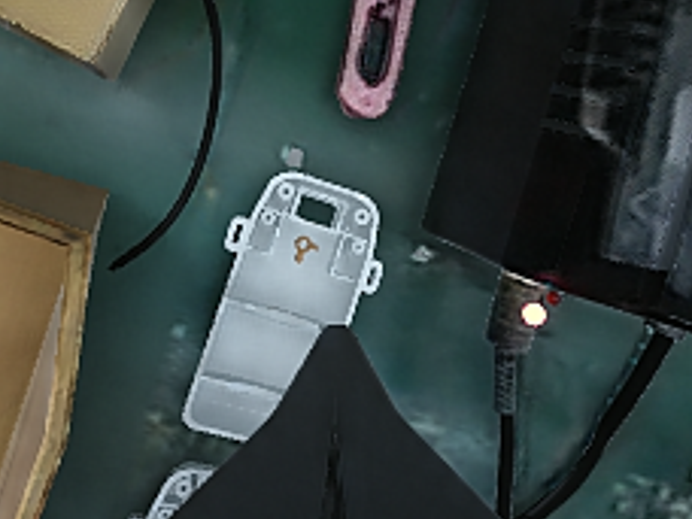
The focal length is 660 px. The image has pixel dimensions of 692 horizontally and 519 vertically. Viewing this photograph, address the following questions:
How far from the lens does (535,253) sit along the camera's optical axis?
0.169 meters

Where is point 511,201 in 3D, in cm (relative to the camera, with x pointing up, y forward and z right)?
(1.7, 17.8, 4.5)

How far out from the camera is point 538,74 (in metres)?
0.180

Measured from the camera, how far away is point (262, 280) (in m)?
0.226

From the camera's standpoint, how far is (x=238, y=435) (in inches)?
8.76

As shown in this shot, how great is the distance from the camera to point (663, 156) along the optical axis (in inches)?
6.34

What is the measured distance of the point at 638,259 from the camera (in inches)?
6.48

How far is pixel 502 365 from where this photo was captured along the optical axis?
225 mm

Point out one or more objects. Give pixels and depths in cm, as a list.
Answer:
- black soldering station (569,128): 16.5 cm
- black power cable (629,396): 24.8 cm
- pink thread snips (383,53): 22.0 cm

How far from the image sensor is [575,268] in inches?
6.48
